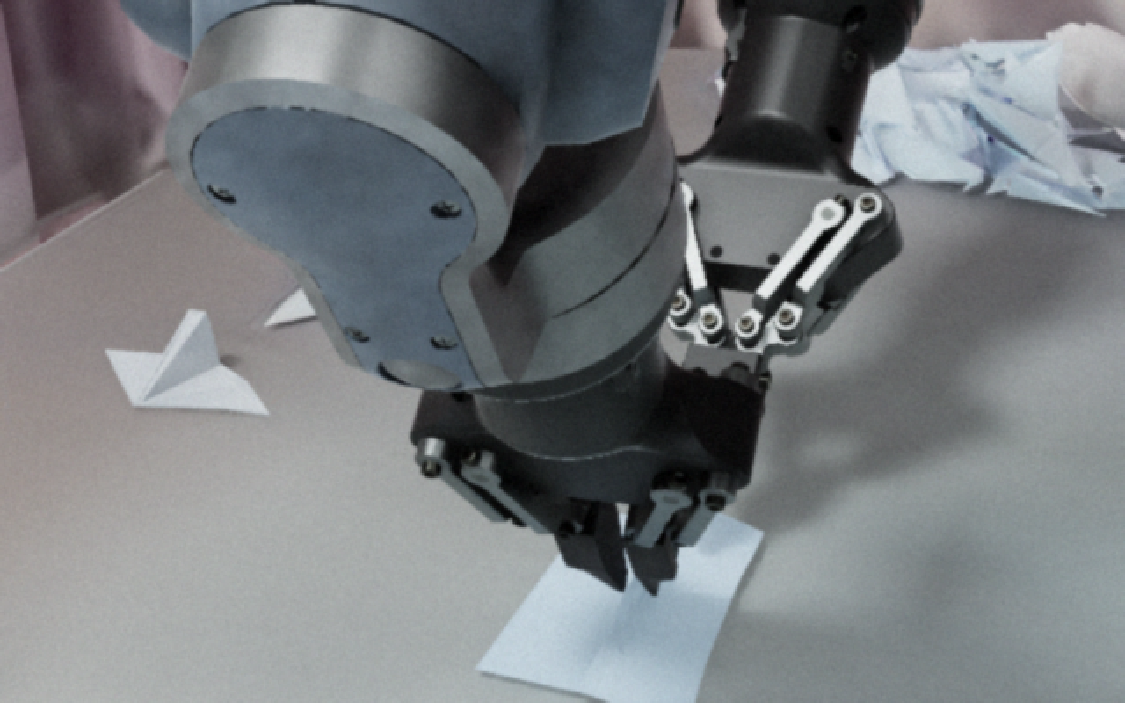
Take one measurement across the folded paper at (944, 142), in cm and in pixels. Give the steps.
True span ≈ 5.4 cm
Opposite edges: (878, 127), (980, 151)
Span in pixels = √((980 − 878)² + (151 − 127)²) = 105 px
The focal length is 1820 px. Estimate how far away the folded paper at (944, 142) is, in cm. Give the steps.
Distance from the camera = focal length × true span / span in pixels = 1820 × 5.4 / 105 = 93.6 cm
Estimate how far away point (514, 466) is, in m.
0.492
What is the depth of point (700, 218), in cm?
62.0
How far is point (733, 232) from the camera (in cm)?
61.4
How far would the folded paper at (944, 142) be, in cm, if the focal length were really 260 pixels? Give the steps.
Distance from the camera = focal length × true span / span in pixels = 260 × 5.4 / 105 = 13.4 cm
